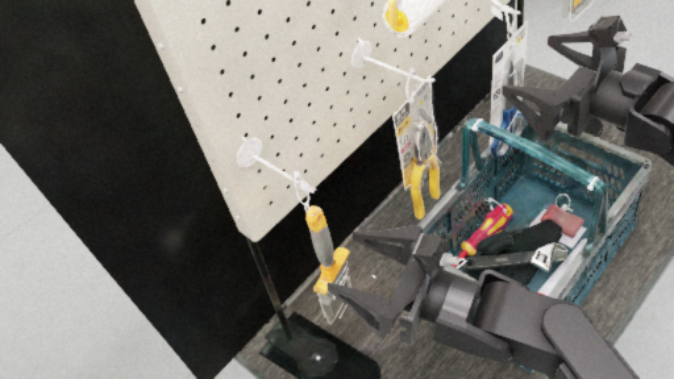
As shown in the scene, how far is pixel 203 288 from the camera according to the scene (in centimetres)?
88.6

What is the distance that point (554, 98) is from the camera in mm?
776

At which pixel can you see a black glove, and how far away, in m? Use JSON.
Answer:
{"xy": [490, 246], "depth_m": 1.018}

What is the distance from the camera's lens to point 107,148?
0.667m

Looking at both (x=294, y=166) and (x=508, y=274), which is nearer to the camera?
(x=294, y=166)

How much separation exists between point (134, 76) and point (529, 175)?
695 millimetres

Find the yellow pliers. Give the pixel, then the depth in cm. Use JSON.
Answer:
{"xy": [412, 123], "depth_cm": 80.7}

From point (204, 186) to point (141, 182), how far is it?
94mm

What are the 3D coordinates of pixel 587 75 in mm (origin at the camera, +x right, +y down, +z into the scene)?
(284, -129, 787)

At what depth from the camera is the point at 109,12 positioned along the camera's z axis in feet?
1.994

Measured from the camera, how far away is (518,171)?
1123 millimetres

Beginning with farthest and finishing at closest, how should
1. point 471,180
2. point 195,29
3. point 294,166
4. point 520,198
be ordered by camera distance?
point 520,198, point 471,180, point 294,166, point 195,29

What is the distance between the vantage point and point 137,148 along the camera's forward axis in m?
0.697

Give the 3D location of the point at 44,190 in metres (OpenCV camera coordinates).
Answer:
(-0.266, 0.001, 0.630)

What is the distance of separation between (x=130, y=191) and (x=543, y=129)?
0.468 meters

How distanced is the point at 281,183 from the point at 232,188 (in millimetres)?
78

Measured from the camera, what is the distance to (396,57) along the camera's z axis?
85.1cm

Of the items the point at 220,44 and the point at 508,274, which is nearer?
the point at 220,44

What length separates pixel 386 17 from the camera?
65.7cm
